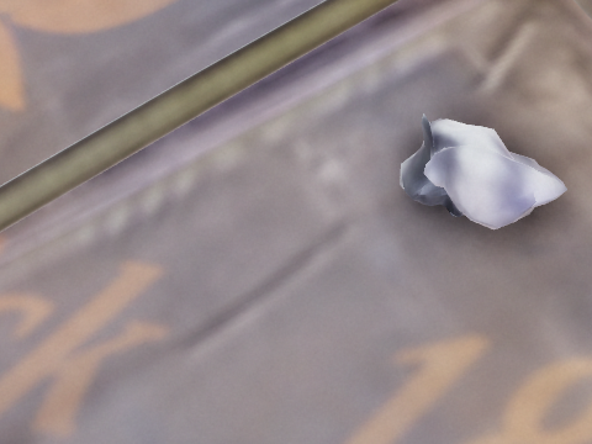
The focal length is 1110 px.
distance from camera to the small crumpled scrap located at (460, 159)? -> 19.7 cm.
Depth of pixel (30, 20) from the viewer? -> 26.5 cm.
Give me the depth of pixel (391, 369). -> 20.0 cm.
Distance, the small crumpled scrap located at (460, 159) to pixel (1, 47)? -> 12.0 cm.
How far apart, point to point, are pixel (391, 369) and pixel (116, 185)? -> 7.2 cm.
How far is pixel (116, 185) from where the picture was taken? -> 23.3 cm.
